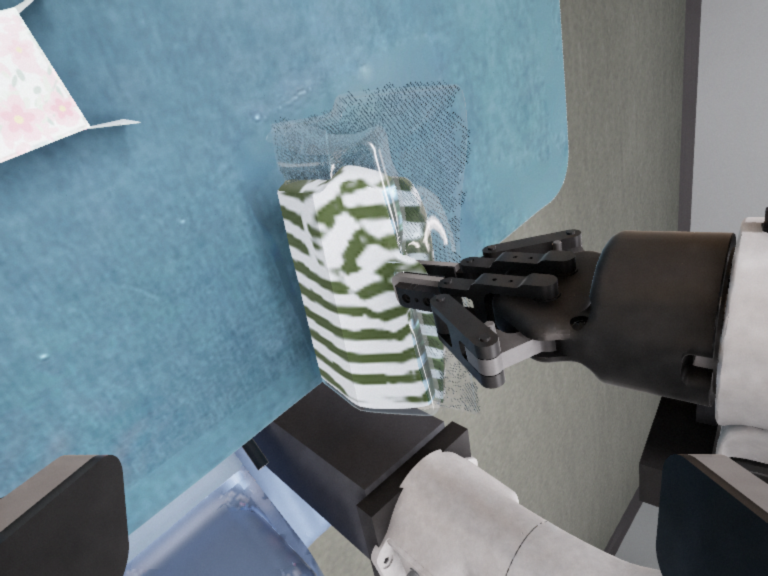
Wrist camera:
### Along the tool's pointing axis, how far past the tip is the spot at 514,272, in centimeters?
about 18.8cm

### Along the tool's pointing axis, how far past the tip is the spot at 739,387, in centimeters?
about 8.6cm

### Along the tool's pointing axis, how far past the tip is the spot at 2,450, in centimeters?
about 19.5cm

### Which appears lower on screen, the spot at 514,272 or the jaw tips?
the jaw tips

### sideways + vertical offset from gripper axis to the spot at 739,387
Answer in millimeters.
126mm to the right, 13mm down

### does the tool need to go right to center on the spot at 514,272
yep

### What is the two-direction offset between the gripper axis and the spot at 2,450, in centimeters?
23.5cm to the left, 9.4cm down

